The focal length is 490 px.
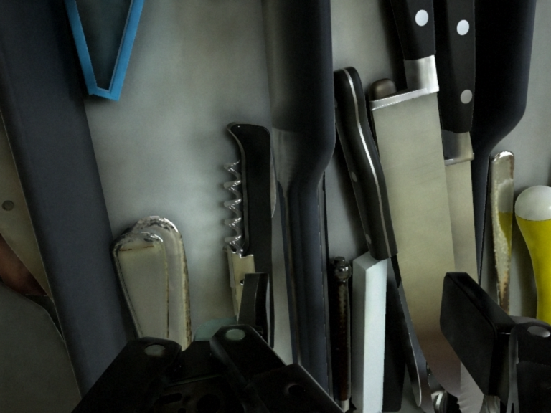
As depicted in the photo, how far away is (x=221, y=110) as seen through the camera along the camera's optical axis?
8.94 inches

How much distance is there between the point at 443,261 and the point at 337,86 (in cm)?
12.3

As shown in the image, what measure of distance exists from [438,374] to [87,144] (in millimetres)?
244

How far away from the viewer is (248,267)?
9.57 inches

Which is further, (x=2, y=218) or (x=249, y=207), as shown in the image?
(x=249, y=207)

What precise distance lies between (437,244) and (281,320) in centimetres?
9.8

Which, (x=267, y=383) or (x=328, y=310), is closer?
(x=267, y=383)

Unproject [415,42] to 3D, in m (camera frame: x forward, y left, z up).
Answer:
(0.232, -0.066, 0.078)

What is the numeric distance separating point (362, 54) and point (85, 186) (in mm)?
145

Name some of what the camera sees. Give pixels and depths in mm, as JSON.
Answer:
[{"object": "kitchen knife", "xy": [351, 95], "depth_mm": 227}, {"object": "white rectangular bar", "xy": [372, 305], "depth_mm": 272}, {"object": "black corkscrew", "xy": [255, 216], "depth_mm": 238}, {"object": "slender dark utensil", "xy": [342, 343], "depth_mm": 280}]

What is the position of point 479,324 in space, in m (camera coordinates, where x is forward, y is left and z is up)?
(0.135, -0.056, -0.033)

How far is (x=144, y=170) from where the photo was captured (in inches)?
8.78

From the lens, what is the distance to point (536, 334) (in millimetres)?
117

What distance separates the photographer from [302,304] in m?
0.270

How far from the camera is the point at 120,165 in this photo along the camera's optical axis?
219 mm

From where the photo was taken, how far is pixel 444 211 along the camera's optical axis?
0.272m

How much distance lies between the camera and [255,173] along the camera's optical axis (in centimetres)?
23.2

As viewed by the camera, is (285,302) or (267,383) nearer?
(267,383)
